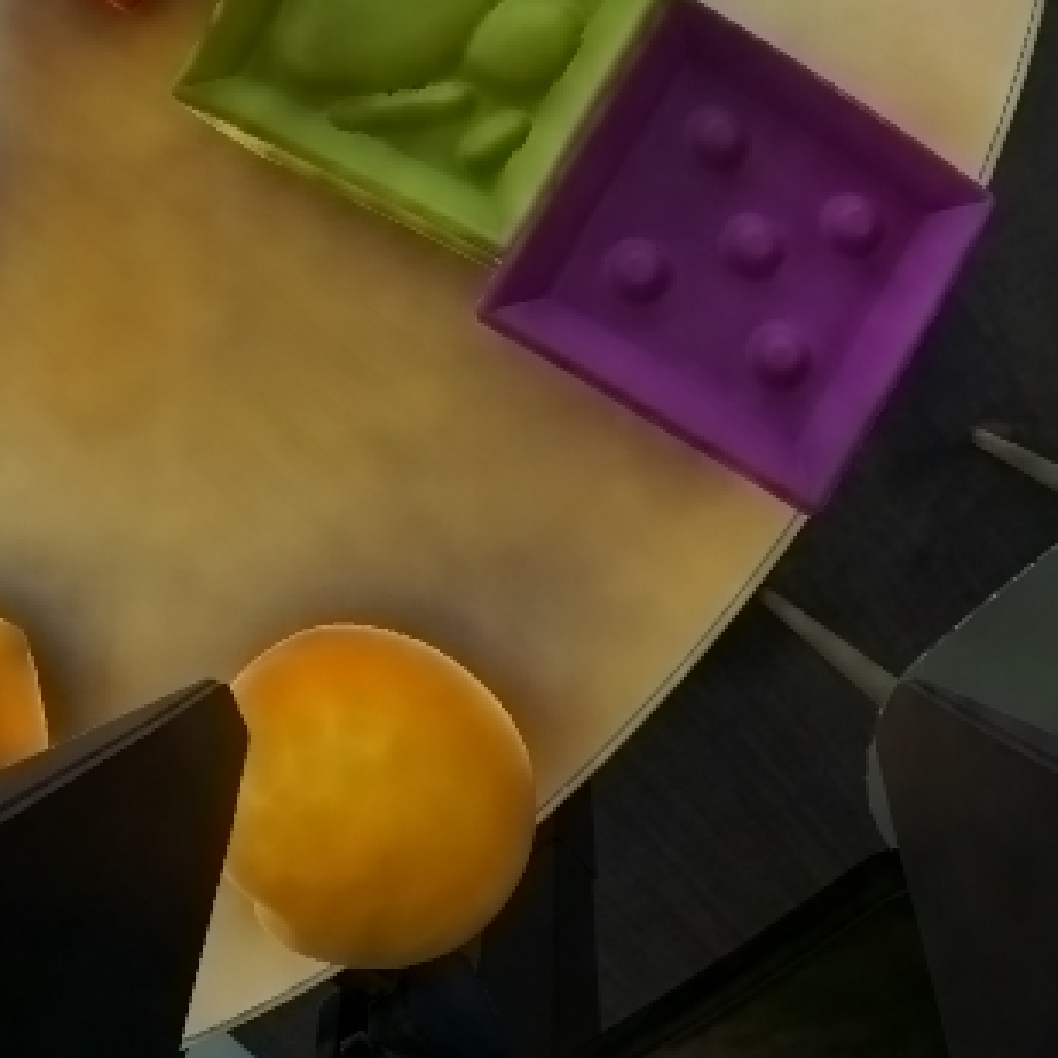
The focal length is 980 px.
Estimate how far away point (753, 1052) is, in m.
0.246
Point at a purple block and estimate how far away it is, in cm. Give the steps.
Position in the image: (743, 194)
Edges: (570, 149), (913, 354)
Apparent size = √((913 - 570)² + (354 - 149)²) = 400 px
True size ≈ 5.5 cm
Distance from the camera = focal length · true size / apparent size = 980 · 5.5 / 400 = 13.5 cm
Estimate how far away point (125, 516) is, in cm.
18.9
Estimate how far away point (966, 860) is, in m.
0.083
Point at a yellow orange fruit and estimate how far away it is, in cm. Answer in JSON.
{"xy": [379, 750], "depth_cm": 14.5}
